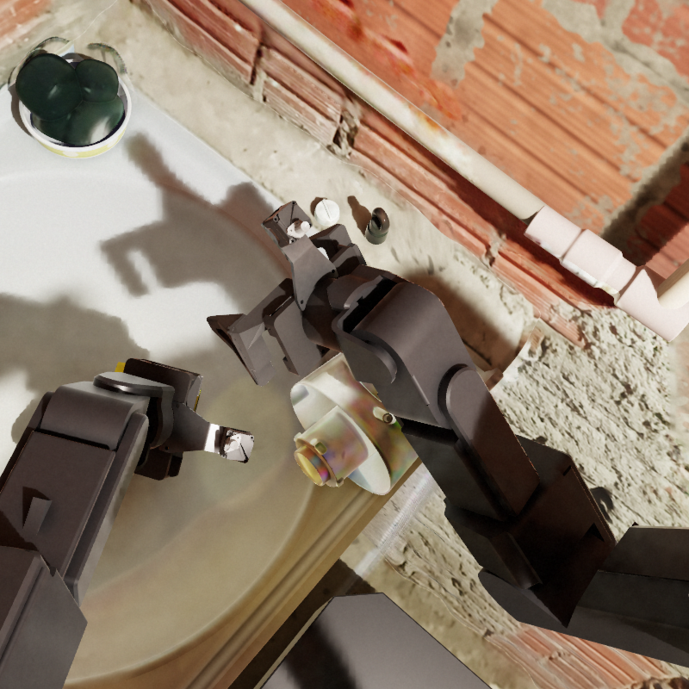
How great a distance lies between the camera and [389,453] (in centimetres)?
73.8

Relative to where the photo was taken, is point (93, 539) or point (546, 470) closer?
point (93, 539)

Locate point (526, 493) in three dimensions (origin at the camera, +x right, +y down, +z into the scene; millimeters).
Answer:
(152, 124, 704)

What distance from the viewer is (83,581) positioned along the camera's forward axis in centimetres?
56.1

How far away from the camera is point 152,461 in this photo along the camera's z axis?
30.42 inches

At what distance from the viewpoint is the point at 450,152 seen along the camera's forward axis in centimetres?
73.6

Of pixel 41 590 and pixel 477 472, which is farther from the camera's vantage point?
pixel 477 472

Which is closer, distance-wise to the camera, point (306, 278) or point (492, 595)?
point (306, 278)

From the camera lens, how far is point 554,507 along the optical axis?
723 mm

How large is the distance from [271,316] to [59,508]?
0.697 ft

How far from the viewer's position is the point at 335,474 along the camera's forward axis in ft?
2.441

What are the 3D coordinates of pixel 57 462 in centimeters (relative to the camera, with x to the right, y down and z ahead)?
(-20.0, 8.3, 58.4)

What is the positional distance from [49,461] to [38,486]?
2.1cm

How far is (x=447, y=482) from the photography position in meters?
0.717

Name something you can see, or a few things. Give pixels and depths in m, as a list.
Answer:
- beige wall pipes (634, 297): 0.699 m

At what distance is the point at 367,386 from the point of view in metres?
0.752

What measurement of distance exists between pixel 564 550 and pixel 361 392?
0.226 metres

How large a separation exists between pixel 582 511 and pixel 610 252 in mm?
229
